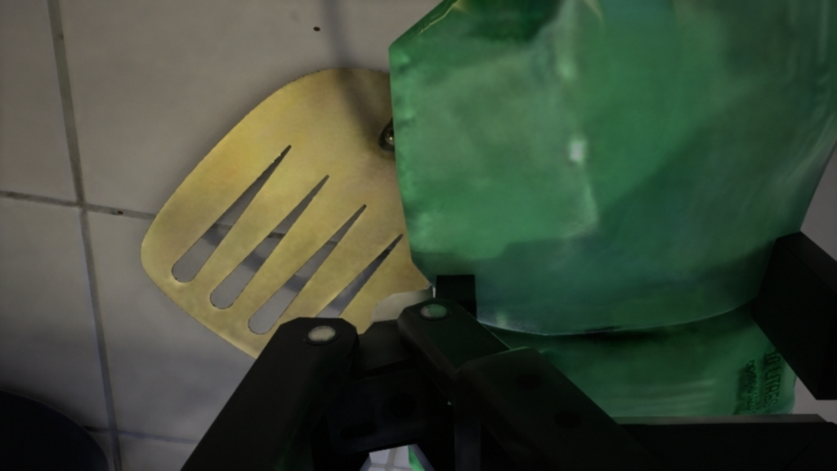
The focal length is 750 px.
| depth of the spatula at (330, 136) | 20.3 cm |
| Own-frame vertical gripper shift toward the spatula at (330, 136) | up |
| the spatula at (330, 136) lateral displacement from the gripper axis | left 6.8 cm |
